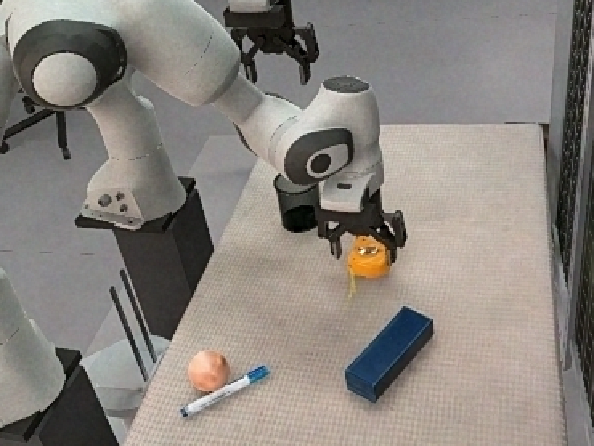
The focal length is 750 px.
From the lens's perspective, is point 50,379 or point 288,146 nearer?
point 288,146

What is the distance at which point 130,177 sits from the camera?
1.452 metres

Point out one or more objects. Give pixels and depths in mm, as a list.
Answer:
- blue box (413, 329): 1127 mm
- orange pink ball (212, 368): 1105 mm
- yellow tape measure (373, 252): 1278 mm

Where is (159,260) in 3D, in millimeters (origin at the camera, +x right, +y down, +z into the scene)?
(-286, 79, 1558)

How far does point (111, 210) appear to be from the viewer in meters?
1.524

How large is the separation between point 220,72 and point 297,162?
0.198 m

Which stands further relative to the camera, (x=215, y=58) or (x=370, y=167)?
(x=370, y=167)

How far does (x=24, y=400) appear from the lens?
3.679ft

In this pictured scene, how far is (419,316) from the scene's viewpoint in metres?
1.146

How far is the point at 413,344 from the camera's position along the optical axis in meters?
1.110

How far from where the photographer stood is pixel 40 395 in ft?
3.728

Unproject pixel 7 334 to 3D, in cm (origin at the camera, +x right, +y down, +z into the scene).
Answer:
(-41.6, 16.0, 106.7)

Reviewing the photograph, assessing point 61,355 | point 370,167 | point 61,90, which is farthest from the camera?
point 61,355

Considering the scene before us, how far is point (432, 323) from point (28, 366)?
0.608 metres

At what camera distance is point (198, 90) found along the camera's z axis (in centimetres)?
91.7

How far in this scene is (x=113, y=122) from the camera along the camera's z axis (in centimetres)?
137.1

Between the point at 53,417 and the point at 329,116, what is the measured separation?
2.054 feet

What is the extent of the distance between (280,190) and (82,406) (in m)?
0.504
